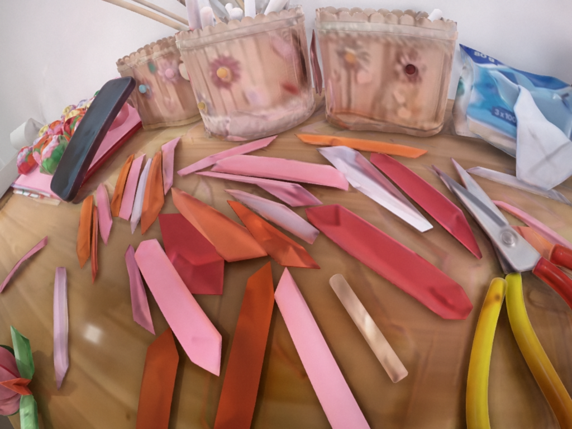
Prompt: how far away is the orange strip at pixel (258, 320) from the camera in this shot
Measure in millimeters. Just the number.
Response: 107

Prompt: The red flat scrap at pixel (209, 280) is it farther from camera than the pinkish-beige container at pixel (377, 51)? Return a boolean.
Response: False

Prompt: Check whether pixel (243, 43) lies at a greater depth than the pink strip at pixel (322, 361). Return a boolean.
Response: True

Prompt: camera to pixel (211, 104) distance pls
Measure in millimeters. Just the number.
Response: 195

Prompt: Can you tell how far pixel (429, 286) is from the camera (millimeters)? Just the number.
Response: 103

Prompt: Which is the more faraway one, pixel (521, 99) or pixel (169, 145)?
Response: pixel (169, 145)

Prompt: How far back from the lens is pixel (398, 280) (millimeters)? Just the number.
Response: 109

